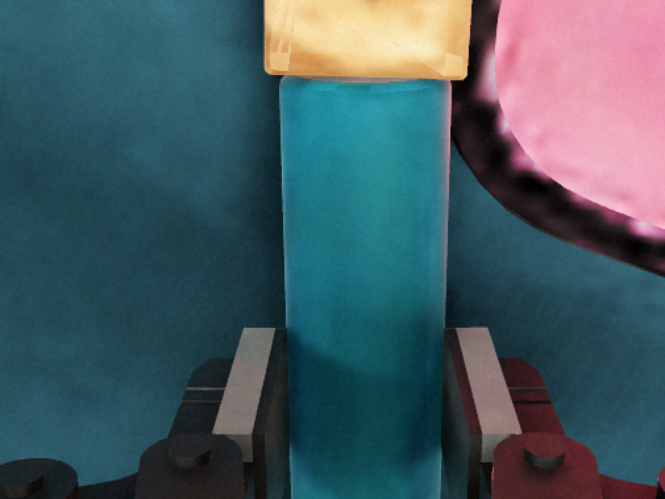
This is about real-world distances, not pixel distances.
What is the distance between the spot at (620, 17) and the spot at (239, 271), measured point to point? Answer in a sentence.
The distance separating the spot at (620, 17) and the spot at (239, 271) is roughly 0.076m.
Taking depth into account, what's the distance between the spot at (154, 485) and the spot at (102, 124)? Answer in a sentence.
The direct distance between the spot at (154, 485) and the spot at (102, 124) works out to 0.074m.
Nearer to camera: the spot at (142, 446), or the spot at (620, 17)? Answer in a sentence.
The nearer to the camera, of the spot at (142, 446) and the spot at (620, 17), is the spot at (620, 17).
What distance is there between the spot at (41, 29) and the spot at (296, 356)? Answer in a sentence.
The spot at (41, 29) and the spot at (296, 356) are 0.066m apart.
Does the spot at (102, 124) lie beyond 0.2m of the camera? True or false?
false
